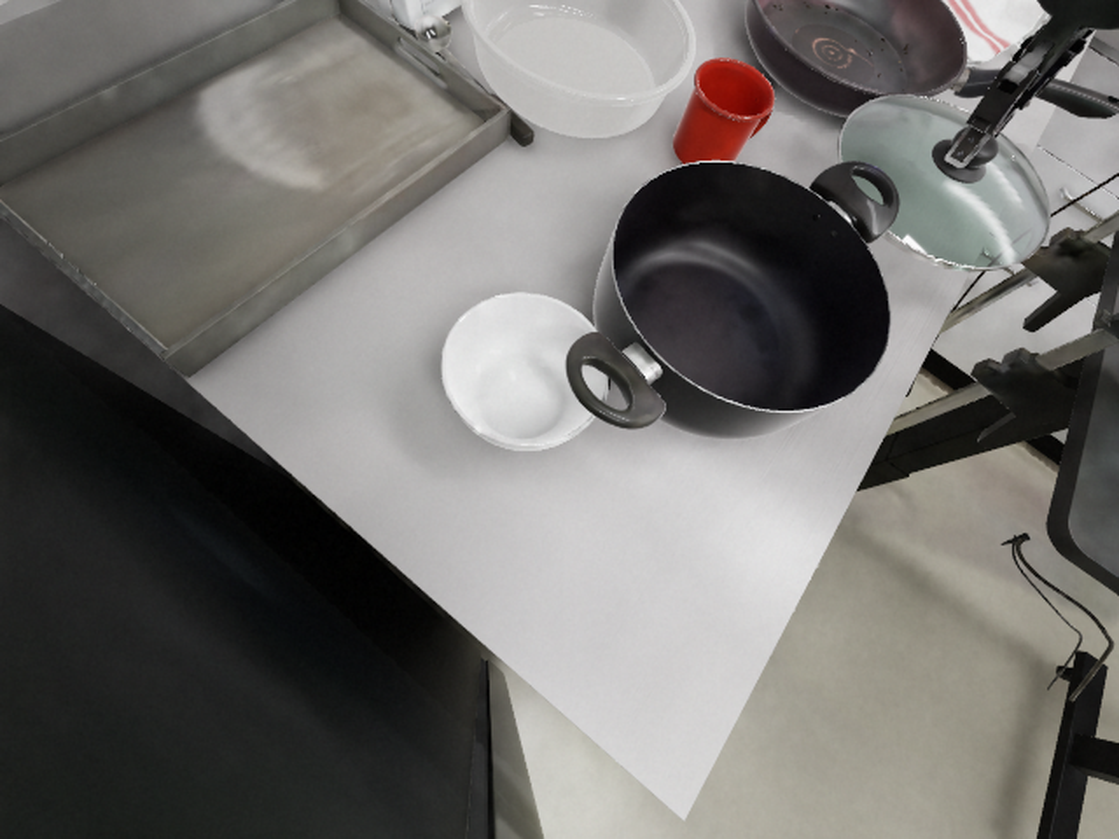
For the black pot located at (785, 299), the width is 256 mm.
Measured from the camera, the closer of the white bowl located at (521, 352) and the red cup located at (735, 109) is the white bowl.
The grey tray is at a depth of 477 mm.
From the lens, the black pot located at (785, 299) is about 513 mm away.
